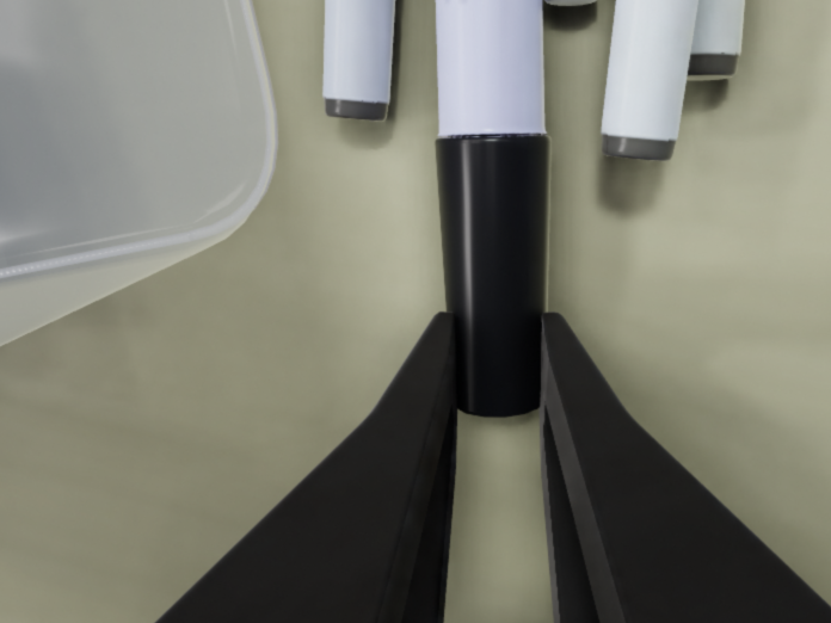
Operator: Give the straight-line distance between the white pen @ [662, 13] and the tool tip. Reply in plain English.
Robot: Measured at the fingertips, my distance to the white pen @ [662, 13] is 5.5cm.
